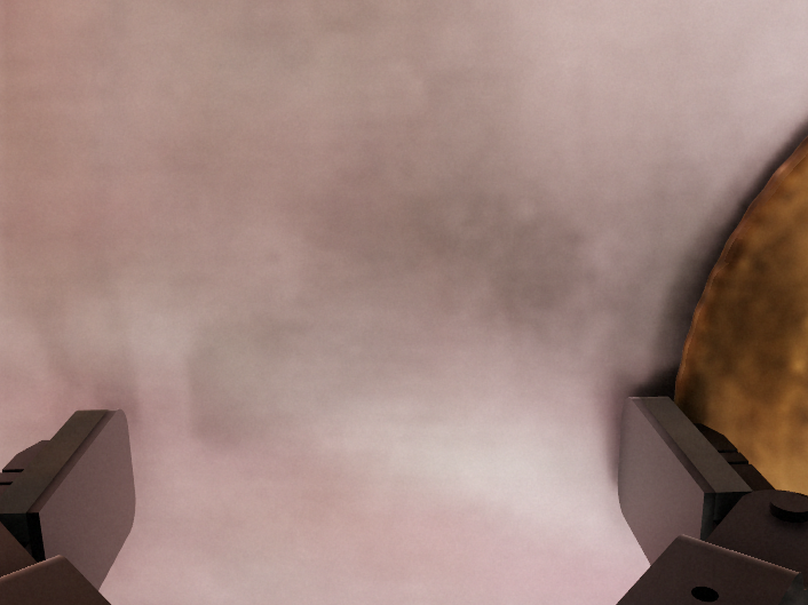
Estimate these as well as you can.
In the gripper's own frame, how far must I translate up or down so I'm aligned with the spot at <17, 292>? 1.0 inches up.
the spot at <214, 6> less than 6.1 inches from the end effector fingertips Yes.
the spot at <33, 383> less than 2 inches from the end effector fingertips No.
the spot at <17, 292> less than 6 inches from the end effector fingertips Yes.
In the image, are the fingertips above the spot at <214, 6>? No.
